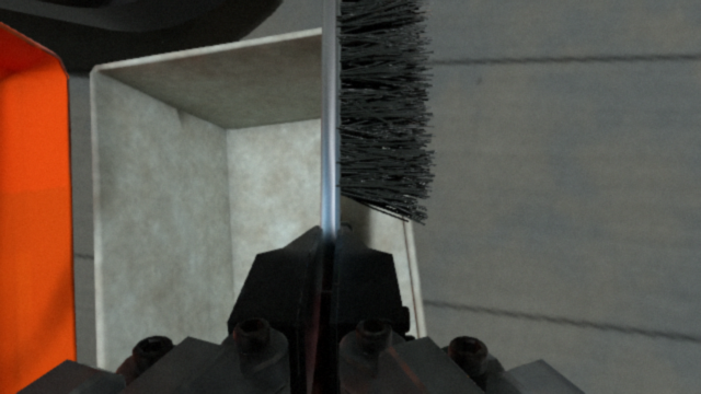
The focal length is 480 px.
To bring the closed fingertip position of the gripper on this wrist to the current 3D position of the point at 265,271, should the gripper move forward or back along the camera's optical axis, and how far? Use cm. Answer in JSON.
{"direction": "back", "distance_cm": 4.5}

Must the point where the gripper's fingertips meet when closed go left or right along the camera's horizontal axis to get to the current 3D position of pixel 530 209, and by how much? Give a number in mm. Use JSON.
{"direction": "right", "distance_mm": 132}

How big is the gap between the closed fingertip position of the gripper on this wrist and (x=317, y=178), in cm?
23.8

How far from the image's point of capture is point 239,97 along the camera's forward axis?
324 millimetres

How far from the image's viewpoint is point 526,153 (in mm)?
338

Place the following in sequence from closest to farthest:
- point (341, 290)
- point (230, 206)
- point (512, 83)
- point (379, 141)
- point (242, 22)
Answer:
point (341, 290) → point (379, 141) → point (512, 83) → point (230, 206) → point (242, 22)

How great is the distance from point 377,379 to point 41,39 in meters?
0.575

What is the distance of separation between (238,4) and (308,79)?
0.177m

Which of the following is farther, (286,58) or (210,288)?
(210,288)

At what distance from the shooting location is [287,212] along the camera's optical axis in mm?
376

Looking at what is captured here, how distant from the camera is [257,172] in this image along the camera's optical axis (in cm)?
38.5

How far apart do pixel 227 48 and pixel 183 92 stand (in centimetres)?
7.1

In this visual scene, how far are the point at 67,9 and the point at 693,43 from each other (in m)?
0.448

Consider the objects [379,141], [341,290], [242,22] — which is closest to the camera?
[341,290]

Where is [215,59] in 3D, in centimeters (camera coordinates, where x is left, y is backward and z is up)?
(7.6, -26.6, 7.7)

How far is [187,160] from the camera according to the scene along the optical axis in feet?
1.122

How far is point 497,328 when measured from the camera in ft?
1.094

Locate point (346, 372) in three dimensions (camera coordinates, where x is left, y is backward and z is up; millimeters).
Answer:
(1, -67, -25)

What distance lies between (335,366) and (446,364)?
3.0 centimetres

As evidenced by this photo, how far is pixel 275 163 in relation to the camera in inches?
15.06

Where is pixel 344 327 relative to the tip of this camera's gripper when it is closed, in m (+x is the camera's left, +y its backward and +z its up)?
(-0.004, 0.061, -0.011)

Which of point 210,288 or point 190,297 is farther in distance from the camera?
point 210,288

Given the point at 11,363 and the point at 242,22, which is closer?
the point at 11,363

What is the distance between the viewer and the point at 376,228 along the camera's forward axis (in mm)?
360

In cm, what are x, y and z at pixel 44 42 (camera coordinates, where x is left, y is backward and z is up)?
(31.8, -49.4, 16.1)

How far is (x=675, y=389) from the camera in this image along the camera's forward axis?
298mm

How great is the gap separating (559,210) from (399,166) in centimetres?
23.9
